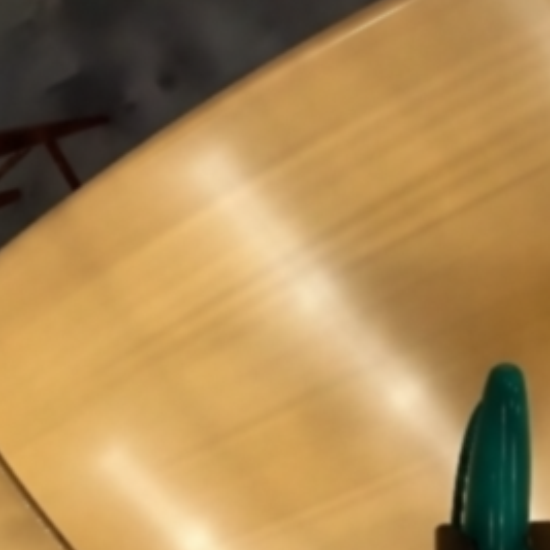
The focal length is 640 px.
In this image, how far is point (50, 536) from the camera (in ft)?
0.608

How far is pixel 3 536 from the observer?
0.190 m

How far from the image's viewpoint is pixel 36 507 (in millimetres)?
185

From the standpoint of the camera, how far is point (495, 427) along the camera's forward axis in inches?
3.71
